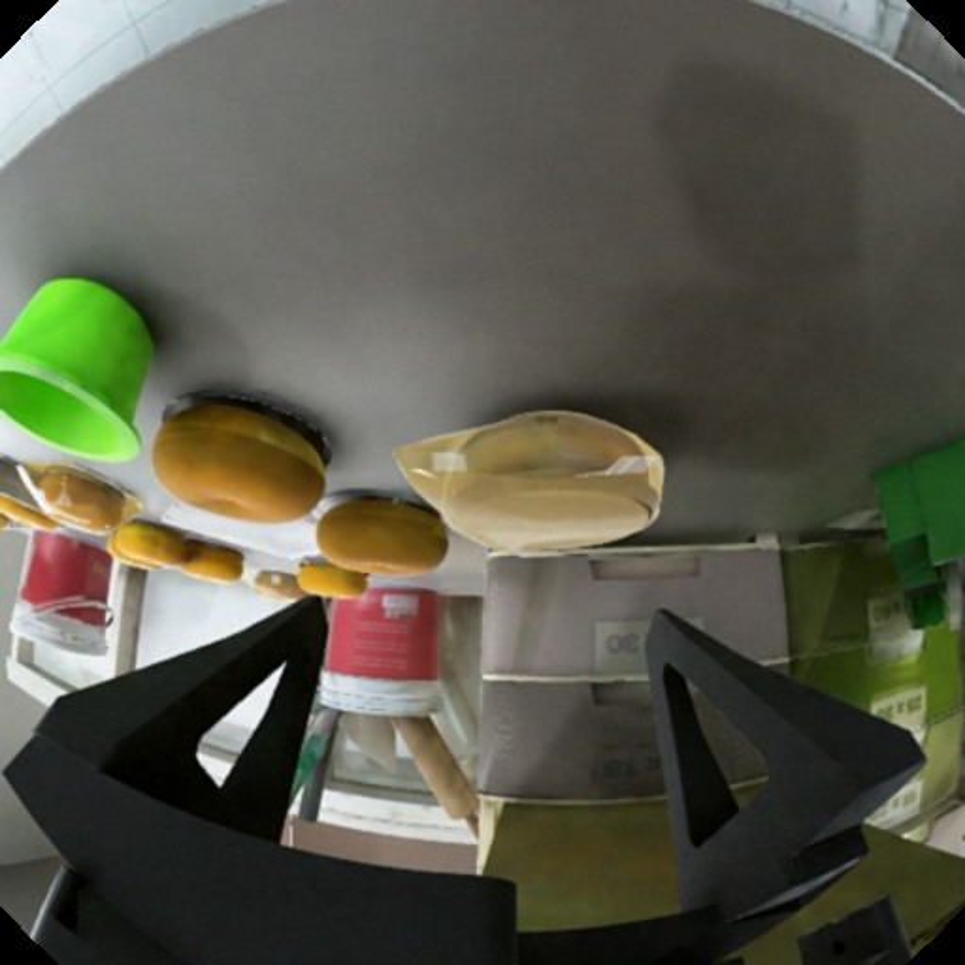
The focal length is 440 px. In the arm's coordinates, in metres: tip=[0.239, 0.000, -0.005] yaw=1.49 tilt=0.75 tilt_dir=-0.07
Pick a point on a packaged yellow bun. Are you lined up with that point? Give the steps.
Packaged yellow bun: at (607, 489)
Where the gripper would land if lowered vertically: (494, 367)
Error right in the image ~ 0.038 m
Error up in the image ~ -0.014 m
Image right, in the arm's axes = (cos(yaw), sin(yaw)) = (cos(1.49), sin(1.49)) = (0.081, 0.997)
Image up, in the arm's axes = (-sin(yaw), cos(yaw)) = (-0.997, 0.081)
Move = error right * image right + error up * image up = 0.038 * (0.081, 0.997) + (-0.014) * (-0.997, 0.081) = (0.017, 0.037) m
Goal = tip + move = (0.239, 0.000) + (0.017, 0.037) = (0.256, 0.037) m
Length of the move = sqrt(0.017**2 + 0.037**2) = 0.041 m
Lined up (within 0.02 m)? 0.041 >= 0.02, so no
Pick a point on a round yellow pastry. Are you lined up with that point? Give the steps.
Round yellow pastry: at (359, 517)
Where the gripper would land if lowered vertically: (494, 367)
Error right in the image ~ -0.074 m
Error up in the image ~ -0.117 m
Image right, in the arm's axes = (cos(yaw), sin(yaw)) = (cos(1.49), sin(1.49)) = (0.081, 0.997)
Image up, in the arm's axes = (-sin(yaw), cos(yaw)) = (-0.997, 0.081)
Move = error right * image right + error up * image up = -0.074 * (0.081, 0.997) + (-0.117) * (-0.997, 0.081) = (0.111, -0.083) m
Goal = tip + move = (0.239, 0.000) + (0.111, -0.083) = (0.350, -0.083) m
Length of the move = sqrt(0.111**2 + (-0.083)**2) = 0.139 m
Lined up (within 0.02 m)? 0.139 >= 0.02, so no
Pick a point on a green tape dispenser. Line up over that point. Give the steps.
Green tape dispenser: at (926, 519)
Where the gripper would land if lowered vertically: (494, 367)
Error right in the image ~ 0.255 m
Error up in the image ~ -0.040 m
Image right, in the arm's axes = (cos(yaw), sin(yaw)) = (cos(1.49), sin(1.49)) = (0.081, 0.997)
Image up, in the arm's axes = (-sin(yaw), cos(yaw)) = (-0.997, 0.081)
Move = error right * image right + error up * image up = 0.255 * (0.081, 0.997) + (-0.040) * (-0.997, 0.081) = (0.061, 0.251) m
Goal = tip + move = (0.239, 0.000) + (0.061, 0.251) = (0.300, 0.251) m
Length of the move = sqrt(0.061**2 + 0.251**2) = 0.258 m
Lined up to begin with (within 0.02 m)? 0.258 >= 0.02, so no
